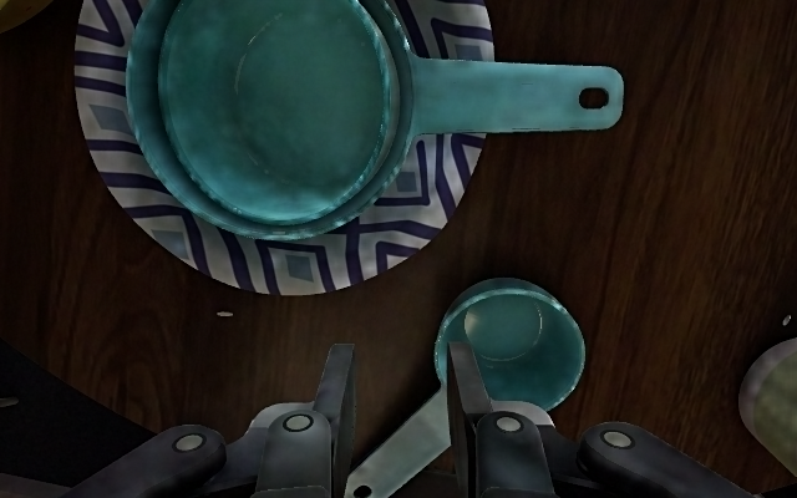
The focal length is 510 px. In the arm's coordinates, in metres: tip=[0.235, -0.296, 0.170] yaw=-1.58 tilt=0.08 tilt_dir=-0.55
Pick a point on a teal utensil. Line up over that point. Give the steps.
Teal utensil: at (255, 126)
Where the gripper would land: (391, 287)
Gap right in the picture ~ -0.054 m
Gap up in the picture ~ 0.072 m
Picture right, in the arm's axes = (cos(yaw), sin(yaw)) = (cos(-1.58), sin(-1.58)) = (-0.009, -1.000)
Picture up, in the arm's axes = (-sin(yaw), cos(yaw)) = (1.000, -0.009)
Move = gap right * picture right + gap up * picture up = -0.054 * (-0.009, -1.000) + 0.072 * (1.000, -0.009) = (0.072, 0.053) m
Goal = tip + move = (0.235, -0.296) + (0.072, 0.053) = (0.307, -0.243) m
Distance to move = sqrt(0.072**2 + 0.053**2) = 0.089 m
Lined up already (within 0.02 m)? 0.089 >= 0.02, so no
